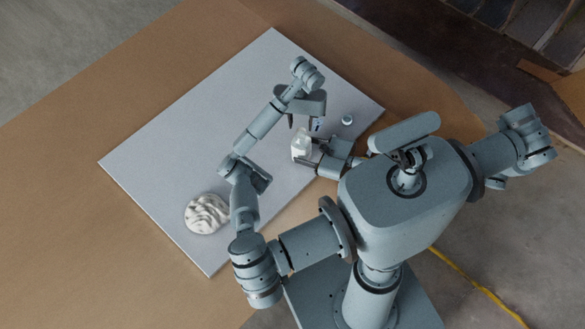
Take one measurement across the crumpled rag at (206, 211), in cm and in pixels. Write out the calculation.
Physical size ≈ 14.6 cm
Edges: (188, 227), (222, 200)
Apparent size = √((222 − 188)² + (227 − 200)²) = 43 px
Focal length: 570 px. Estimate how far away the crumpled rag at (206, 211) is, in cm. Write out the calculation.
Depth = focal length × physical size / apparent size = 570 × 14.6 / 43 = 193.5 cm
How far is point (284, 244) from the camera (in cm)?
129.1
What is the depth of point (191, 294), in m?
1.83
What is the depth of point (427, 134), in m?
1.17
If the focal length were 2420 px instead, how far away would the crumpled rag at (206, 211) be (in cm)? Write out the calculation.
Depth = focal length × physical size / apparent size = 2420 × 14.6 / 43 = 821.7 cm
